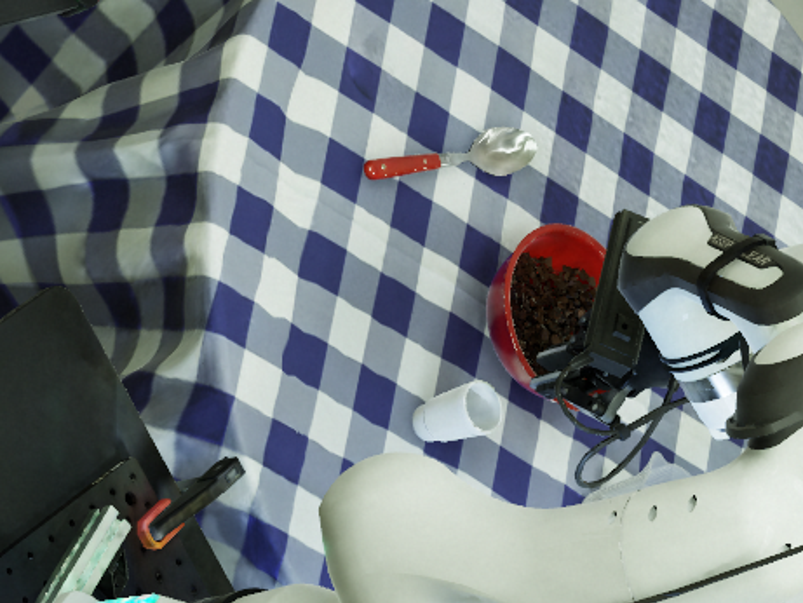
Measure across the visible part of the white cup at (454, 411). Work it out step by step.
Actual size ≈ 7.5 cm
Endpoints: (413, 419), (501, 403)
Size in pixels = √((501 − 413)² + (419 − 403)²) = 89 px
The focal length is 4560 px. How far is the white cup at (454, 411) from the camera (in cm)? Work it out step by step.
Depth = focal length × actual size ÷ size in pixels = 4560 × 7.5 ÷ 89 = 384.3 cm
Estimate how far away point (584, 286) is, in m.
3.913
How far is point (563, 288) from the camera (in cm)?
391.1
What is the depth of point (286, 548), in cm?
363.2
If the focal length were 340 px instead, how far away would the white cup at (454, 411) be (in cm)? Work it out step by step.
Depth = focal length × actual size ÷ size in pixels = 340 × 7.5 ÷ 89 = 28.7 cm
